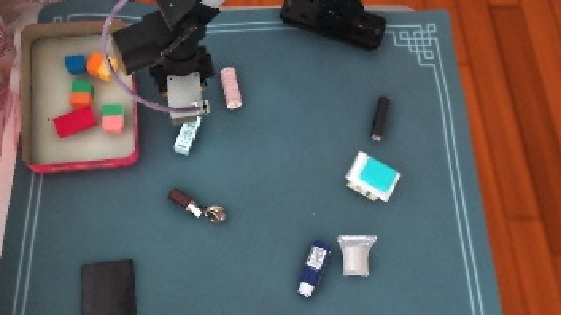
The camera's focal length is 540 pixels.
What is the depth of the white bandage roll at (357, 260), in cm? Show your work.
Actual size ≈ 6.0 cm
Edge pixels: (357, 237), (357, 275)
Size in pixels = 275 - 237 = 38 px
Distance from the camera = focal length * actual size / size in pixels = 540 * 6.0 / 38 = 85.3 cm
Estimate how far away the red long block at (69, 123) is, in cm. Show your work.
Actual size ≈ 6.6 cm
Edge pixels: (55, 129), (93, 115)
Size in pixels = sqrt((93 - 55)^2 + (129 - 115)^2) = 40 px
Distance from the camera = focal length * actual size / size in pixels = 540 * 6.6 / 40 = 89.1 cm
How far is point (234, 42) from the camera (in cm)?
103.0
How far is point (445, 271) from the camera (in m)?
0.89
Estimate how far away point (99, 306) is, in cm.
82.5
